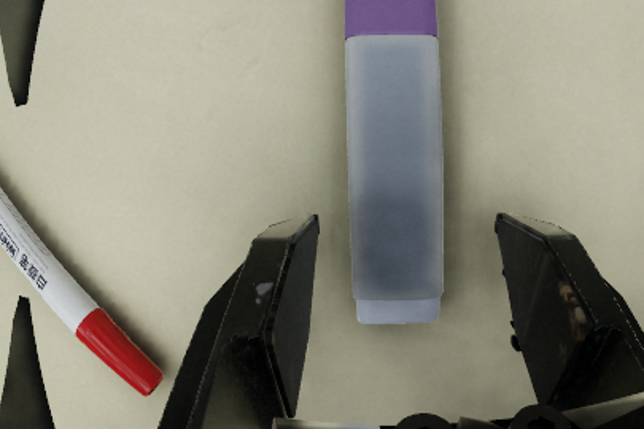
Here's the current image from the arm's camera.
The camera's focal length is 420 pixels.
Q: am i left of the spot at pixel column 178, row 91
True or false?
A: false
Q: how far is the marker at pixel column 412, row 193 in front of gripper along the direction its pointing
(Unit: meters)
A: 0.007
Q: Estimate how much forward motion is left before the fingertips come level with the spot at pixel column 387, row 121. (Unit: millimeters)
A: 16
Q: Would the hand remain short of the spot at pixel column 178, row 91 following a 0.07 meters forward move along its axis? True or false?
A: false
